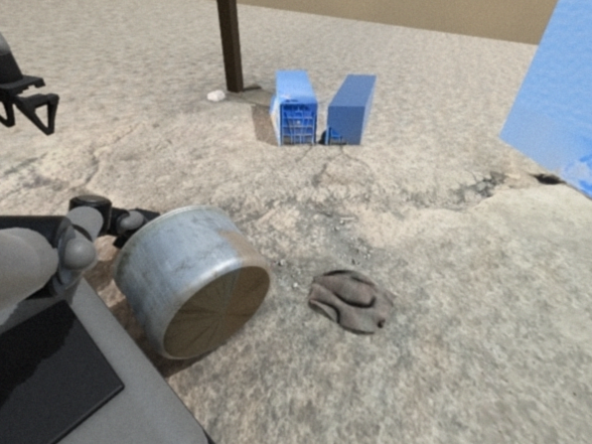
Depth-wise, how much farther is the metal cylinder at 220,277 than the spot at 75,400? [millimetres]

105 millimetres

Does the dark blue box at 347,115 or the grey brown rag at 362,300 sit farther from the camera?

the dark blue box

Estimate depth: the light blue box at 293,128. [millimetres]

1282 millimetres

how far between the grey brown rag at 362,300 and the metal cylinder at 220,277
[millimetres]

353 millimetres

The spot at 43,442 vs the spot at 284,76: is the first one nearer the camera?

yes

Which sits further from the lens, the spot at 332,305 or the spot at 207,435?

the spot at 332,305

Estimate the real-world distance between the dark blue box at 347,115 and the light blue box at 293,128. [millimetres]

230 millimetres

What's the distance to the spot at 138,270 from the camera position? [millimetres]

591 millimetres

